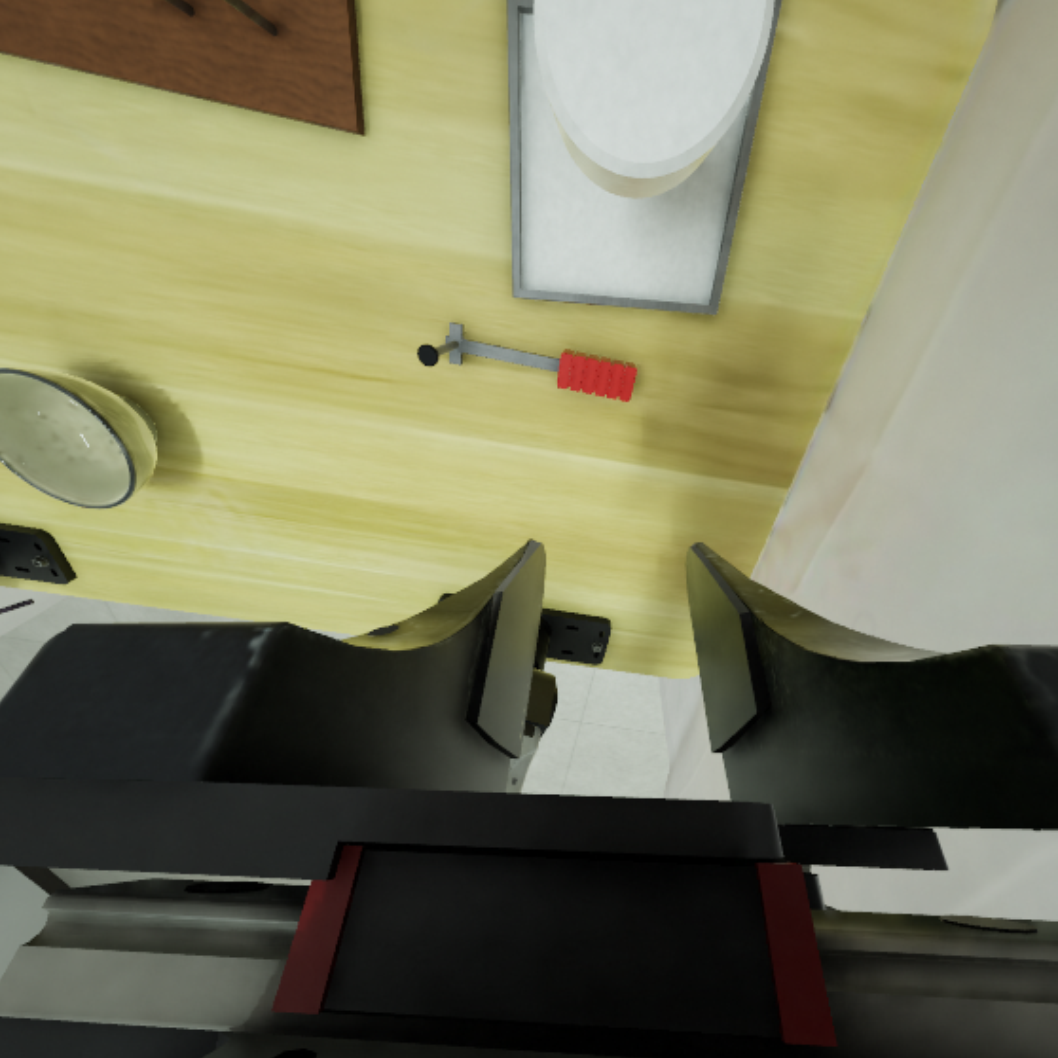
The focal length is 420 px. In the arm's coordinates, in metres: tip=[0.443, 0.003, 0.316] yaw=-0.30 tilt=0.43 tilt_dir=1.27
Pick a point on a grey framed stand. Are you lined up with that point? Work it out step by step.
Grey framed stand: pixel (592, 72)
Spot straight below the gripper: (610, 391)
Offset right in the image ≈ -0.006 m
Offset up in the image ≈ 0.123 m
Image right, in the arm's axes = (cos(yaw), sin(yaw)) = (cos(-0.30), sin(-0.30)) = (0.955, -0.296)
Image up, in the arm's axes = (-sin(yaw), cos(yaw)) = (0.296, 0.955)
Move = offset right * image right + offset up * image up = -0.006 * (0.955, -0.296) + 0.123 * (0.296, 0.955) = (0.031, 0.119) m
New position = tip + move = (0.443, 0.003) + (0.031, 0.119) = (0.474, 0.122) m
Length of the move = sqrt(0.031^2 + 0.119^2) = 0.123 m
Lined up (within 0.02 m)? 0.123 >= 0.02, so no
